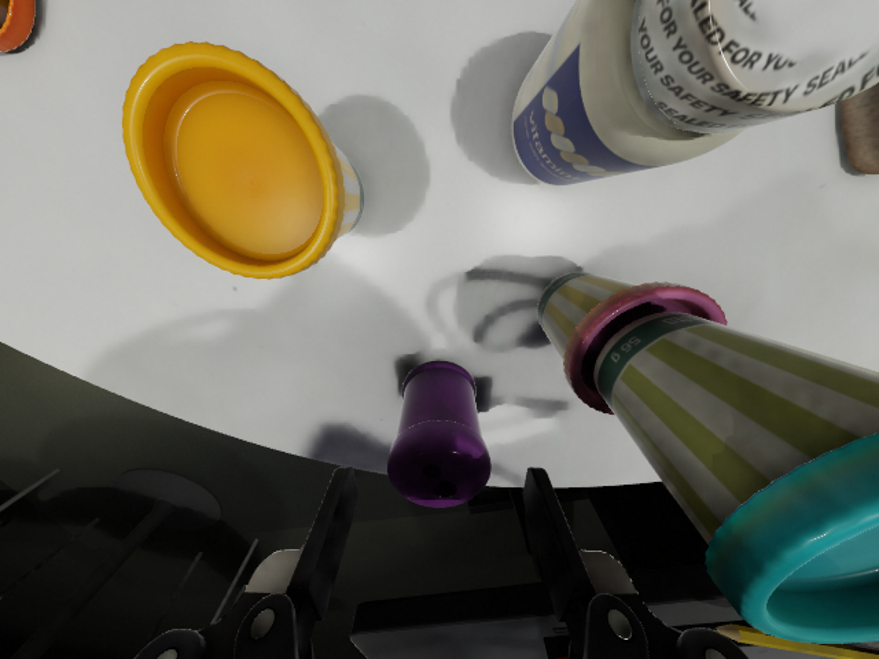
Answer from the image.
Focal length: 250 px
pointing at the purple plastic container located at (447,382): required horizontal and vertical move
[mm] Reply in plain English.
The alignment correction needed for the purple plastic container located at (447,382) in the gripper frame is 4 mm to the right and 21 mm up.
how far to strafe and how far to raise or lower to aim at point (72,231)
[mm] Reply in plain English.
The lateral and vertical move bringing the gripper in line with point (72,231) is 175 mm to the left and 95 mm up.
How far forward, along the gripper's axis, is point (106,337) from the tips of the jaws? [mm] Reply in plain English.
The axial distance from the jaws to point (106,337) is 52 mm.
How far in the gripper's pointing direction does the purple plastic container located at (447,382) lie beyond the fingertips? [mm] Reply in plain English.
Ignoring sideways offset, the purple plastic container located at (447,382) is ahead of the fingertips along the gripper's pointing direction by 33 mm.
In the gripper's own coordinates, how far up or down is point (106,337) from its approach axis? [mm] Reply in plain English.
For the arm to point straight at point (106,337), its up/down shift in the tool frame is 39 mm up.
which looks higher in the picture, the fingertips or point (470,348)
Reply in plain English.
Point (470,348) is higher in the picture.
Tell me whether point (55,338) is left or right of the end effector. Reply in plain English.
The side of the gripper that point (55,338) is on is the left.
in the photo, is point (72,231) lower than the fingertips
No.
